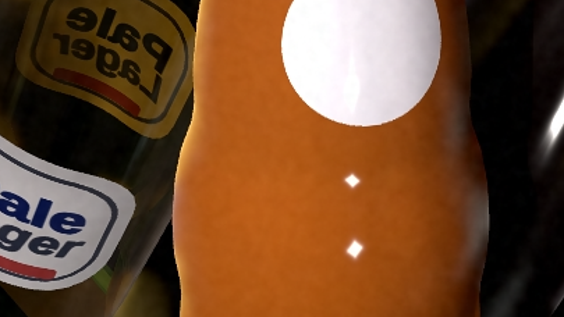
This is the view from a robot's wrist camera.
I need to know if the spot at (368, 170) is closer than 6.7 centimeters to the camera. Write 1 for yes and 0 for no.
0
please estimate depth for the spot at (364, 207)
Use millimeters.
~133 millimeters.
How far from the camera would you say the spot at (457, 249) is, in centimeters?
~14.2 centimeters.
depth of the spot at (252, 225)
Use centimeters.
~13.6 centimeters.
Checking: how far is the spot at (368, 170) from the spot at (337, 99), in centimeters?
~1.1 centimeters.
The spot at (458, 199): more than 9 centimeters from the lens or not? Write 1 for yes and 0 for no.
1
